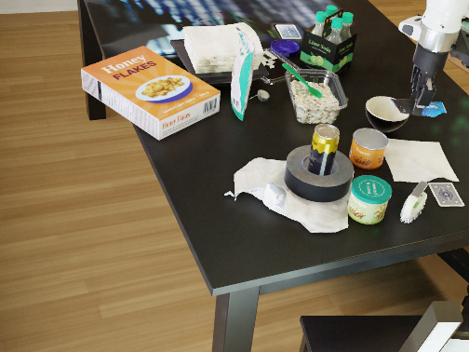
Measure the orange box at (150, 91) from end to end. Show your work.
Physical size ~ 30.5 cm
Edge pixels: (99, 61), (198, 120)
Apparent size = sqrt((198 - 99)**2 + (120 - 61)**2) = 115 px
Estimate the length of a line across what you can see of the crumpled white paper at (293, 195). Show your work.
Physical size ~ 26.9 cm
Edge pixels: (234, 177), (348, 212)
Apparent size = sqrt((348 - 234)**2 + (212 - 177)**2) = 119 px
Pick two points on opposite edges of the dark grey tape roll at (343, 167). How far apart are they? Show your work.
Physical size ~ 15.3 cm
Edge pixels: (284, 168), (351, 180)
Apparent size = sqrt((351 - 284)**2 + (180 - 168)**2) = 68 px
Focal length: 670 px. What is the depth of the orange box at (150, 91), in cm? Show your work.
Depth = focal length * physical size / apparent size = 670 * 30.5 / 115 = 177.7 cm
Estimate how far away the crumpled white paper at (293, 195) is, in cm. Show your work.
Depth = focal length * physical size / apparent size = 670 * 26.9 / 119 = 151.5 cm
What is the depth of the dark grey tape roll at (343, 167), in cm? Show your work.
Depth = focal length * physical size / apparent size = 670 * 15.3 / 68 = 150.8 cm
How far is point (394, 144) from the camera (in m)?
1.707
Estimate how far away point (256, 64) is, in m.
1.817
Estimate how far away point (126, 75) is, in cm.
168.0
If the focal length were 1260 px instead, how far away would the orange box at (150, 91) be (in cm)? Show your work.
Depth = focal length * physical size / apparent size = 1260 * 30.5 / 115 = 334.2 cm
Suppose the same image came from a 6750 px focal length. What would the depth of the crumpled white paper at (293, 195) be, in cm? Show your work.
Depth = focal length * physical size / apparent size = 6750 * 26.9 / 119 = 1525.8 cm
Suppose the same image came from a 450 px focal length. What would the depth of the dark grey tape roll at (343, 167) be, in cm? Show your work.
Depth = focal length * physical size / apparent size = 450 * 15.3 / 68 = 101.2 cm
